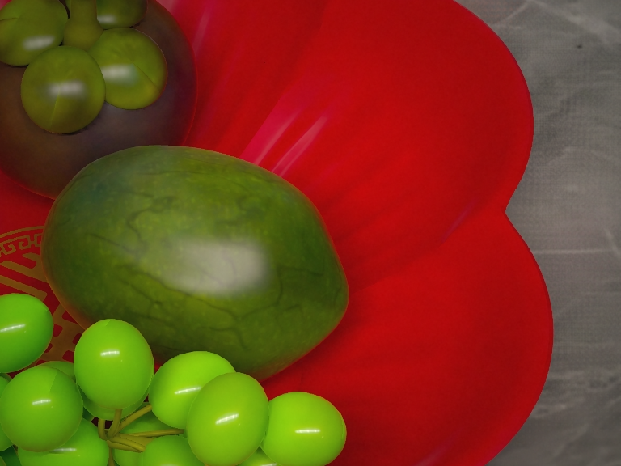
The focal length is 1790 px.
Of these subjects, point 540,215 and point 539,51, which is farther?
point 539,51

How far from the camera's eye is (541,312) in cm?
40.2

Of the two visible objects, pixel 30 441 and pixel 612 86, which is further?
pixel 612 86

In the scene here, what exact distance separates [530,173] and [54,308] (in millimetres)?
135

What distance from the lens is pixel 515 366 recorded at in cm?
39.6

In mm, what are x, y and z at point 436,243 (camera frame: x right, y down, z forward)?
(31, 3, 435)

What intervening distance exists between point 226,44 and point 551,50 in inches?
3.80

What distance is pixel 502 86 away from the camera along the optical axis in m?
0.45

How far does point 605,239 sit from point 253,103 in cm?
10.1

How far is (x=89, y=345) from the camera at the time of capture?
0.37m

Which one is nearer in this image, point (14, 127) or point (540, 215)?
point (14, 127)

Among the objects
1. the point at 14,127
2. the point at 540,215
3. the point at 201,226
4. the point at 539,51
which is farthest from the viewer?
the point at 539,51

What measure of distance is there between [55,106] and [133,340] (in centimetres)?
8.9

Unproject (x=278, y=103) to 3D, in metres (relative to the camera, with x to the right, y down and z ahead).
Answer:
(-0.009, -0.035, 0.480)

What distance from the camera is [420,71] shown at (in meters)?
0.46

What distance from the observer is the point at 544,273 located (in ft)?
1.55

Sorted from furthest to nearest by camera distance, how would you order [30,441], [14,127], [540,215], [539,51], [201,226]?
[539,51]
[540,215]
[14,127]
[201,226]
[30,441]

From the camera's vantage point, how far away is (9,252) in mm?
472

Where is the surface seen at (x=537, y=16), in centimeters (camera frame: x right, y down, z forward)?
(6.7, -6.4, 52.7)

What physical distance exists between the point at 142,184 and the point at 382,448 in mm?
83

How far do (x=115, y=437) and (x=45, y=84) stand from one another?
9.4 centimetres

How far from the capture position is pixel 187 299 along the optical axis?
40.8cm

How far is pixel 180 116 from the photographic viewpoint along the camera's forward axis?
0.46m
